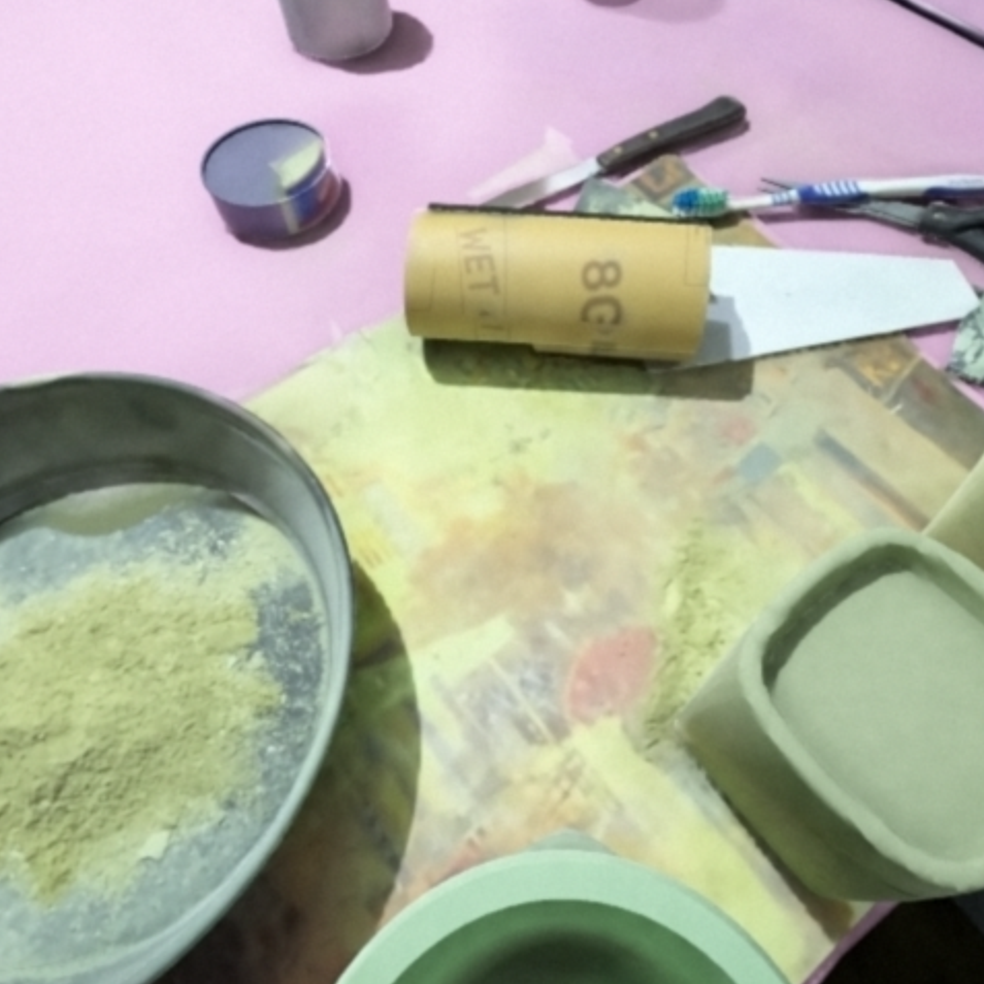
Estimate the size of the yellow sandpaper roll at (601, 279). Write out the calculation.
True size: about 13.0 cm
Endpoints: (404, 268), (709, 286)
Apparent size = sqrt((709 - 404)^2 + (286 - 268)^2) = 306 px
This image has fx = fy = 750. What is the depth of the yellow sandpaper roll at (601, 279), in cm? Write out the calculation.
Distance from the camera = focal length * true size / apparent size = 750 * 13.0 / 306 = 31.9 cm
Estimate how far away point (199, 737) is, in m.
0.273
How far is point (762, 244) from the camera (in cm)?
39.8
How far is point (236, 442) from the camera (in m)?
0.301
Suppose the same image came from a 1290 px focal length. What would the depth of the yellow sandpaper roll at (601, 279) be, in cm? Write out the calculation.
Distance from the camera = focal length * true size / apparent size = 1290 * 13.0 / 306 = 54.8 cm
